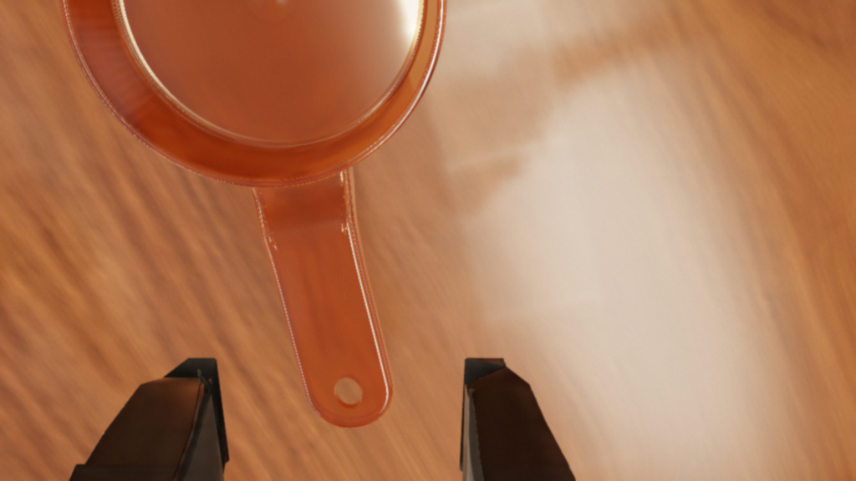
the reddish-brown pan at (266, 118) forward separation from the fingertips along the gripper's pointing direction:
0.077 metres
the spot at (641, 13) lateral side vs the fingertips:
right
required fingertip move to reach the spot at (633, 22):
right by 0.065 metres, up by 0.054 metres and forward by 0.080 metres
